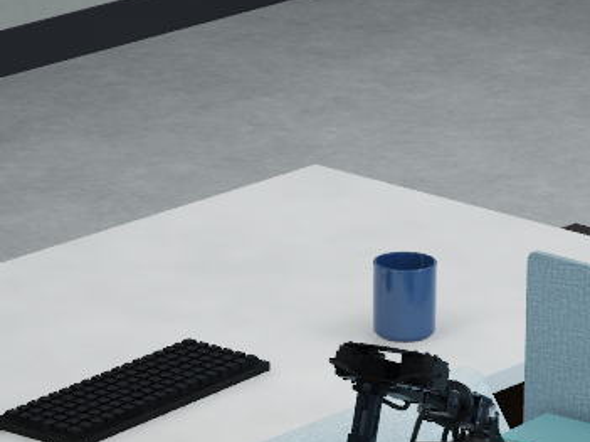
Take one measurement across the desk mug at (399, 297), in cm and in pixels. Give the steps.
Physical size ≈ 7.9 cm
Opposite edges: (373, 297), (436, 297)
Size in the image = 436 - 373 = 63 px
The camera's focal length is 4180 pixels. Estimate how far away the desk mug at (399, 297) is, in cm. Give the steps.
Depth = focal length · physical size / size in the image = 4180 · 7.9 / 63 = 524.2 cm
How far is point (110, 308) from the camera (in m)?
5.286
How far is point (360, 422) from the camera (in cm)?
397.7
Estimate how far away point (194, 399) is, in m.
4.961
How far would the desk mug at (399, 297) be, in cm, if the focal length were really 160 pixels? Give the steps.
Depth = focal length · physical size / size in the image = 160 · 7.9 / 63 = 20.1 cm
